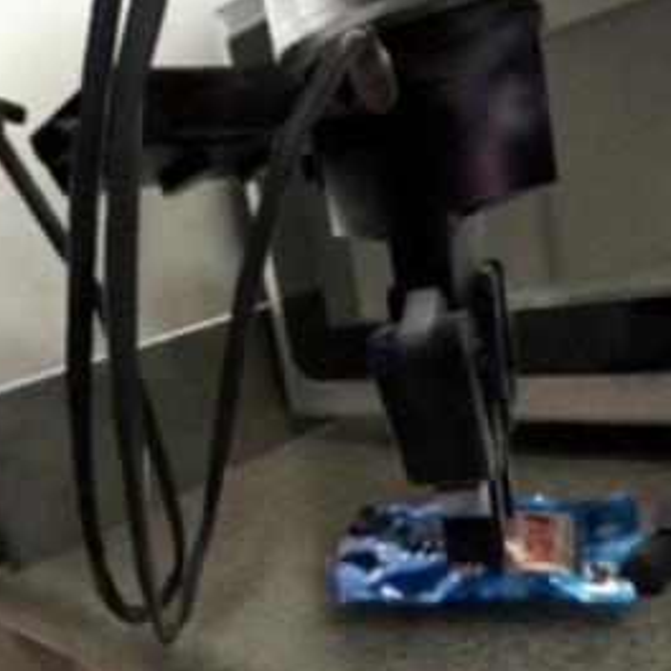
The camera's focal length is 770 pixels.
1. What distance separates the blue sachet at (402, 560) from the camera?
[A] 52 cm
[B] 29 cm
[B] 29 cm
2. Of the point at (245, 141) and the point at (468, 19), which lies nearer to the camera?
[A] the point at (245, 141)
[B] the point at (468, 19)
[B] the point at (468, 19)
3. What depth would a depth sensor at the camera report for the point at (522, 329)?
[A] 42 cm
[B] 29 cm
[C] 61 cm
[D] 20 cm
[A] 42 cm
